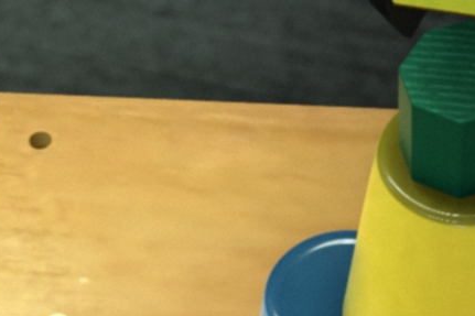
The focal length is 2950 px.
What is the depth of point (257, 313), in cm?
106.3
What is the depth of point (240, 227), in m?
1.09
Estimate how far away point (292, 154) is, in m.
1.10
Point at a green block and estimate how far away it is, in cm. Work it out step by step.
Position in the image: (447, 74)
Edges: (465, 21), (465, 197)
Size in pixels = 197 - 21 = 176 px
Real size ≈ 5.2 cm
Depth = focal length × real size / size in pixels = 2950 × 5.2 / 176 = 87.2 cm
